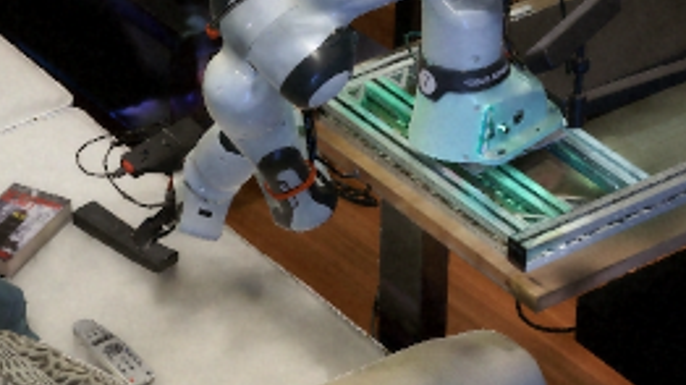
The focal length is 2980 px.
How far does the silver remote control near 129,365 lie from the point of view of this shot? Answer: 421 cm
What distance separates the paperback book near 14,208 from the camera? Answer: 449 cm
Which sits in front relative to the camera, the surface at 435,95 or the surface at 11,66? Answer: The surface at 435,95
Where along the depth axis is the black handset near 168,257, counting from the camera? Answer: 440 cm
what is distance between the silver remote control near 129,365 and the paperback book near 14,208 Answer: 41 cm
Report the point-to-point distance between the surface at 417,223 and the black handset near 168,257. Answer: 44 cm
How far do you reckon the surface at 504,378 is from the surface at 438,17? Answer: 50 cm
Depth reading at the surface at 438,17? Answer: 403 cm
